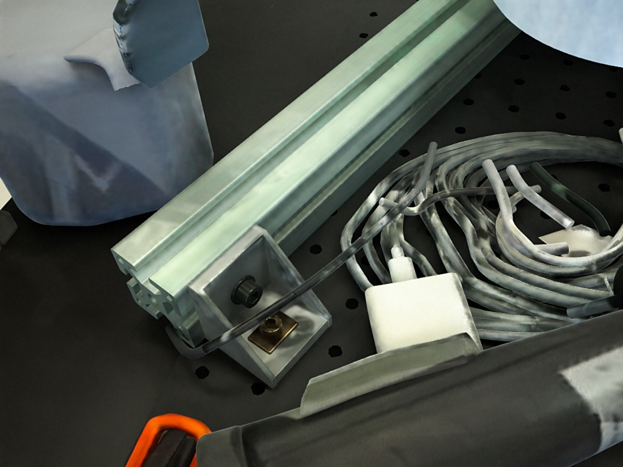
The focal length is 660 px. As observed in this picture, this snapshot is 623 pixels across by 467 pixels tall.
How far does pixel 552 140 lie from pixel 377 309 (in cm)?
14.0

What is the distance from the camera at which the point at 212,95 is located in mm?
416

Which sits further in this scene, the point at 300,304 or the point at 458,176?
the point at 458,176

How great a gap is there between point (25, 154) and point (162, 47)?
0.346ft

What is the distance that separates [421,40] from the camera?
373 millimetres

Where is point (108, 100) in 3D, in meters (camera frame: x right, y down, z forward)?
(-0.088, -0.058, 0.287)

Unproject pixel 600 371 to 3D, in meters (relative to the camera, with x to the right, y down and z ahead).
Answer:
(0.091, 0.043, 0.208)

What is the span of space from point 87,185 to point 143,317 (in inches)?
2.71

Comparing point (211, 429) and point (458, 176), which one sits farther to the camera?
point (458, 176)

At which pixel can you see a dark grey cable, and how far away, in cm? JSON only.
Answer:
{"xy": [223, 338], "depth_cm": 25.2}

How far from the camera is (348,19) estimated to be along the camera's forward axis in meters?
0.461

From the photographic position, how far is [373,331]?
264mm

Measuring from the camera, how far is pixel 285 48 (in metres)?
0.444

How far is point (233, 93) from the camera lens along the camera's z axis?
0.416 m

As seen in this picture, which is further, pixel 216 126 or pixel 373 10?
pixel 373 10

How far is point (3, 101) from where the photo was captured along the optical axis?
27.8 cm

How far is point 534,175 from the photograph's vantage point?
0.339 meters

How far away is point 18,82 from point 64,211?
0.077m
